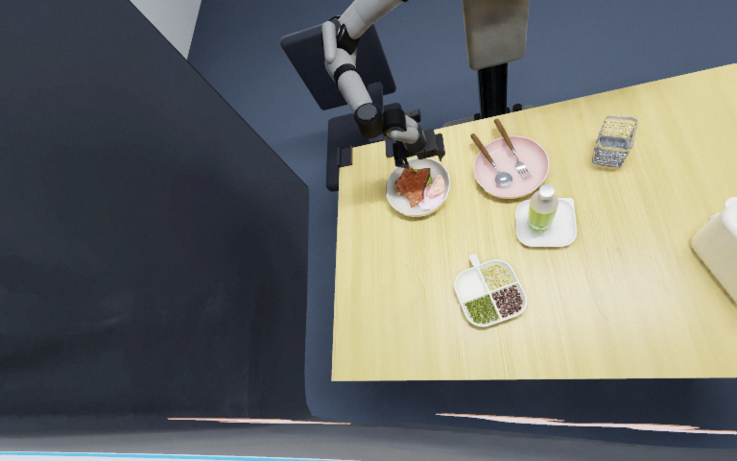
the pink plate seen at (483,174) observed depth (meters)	1.089
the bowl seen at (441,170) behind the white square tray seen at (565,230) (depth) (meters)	0.166
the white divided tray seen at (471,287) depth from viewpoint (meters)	0.977
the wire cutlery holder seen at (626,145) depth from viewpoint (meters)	0.982
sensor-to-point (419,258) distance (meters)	1.056
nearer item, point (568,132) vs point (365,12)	point (365,12)
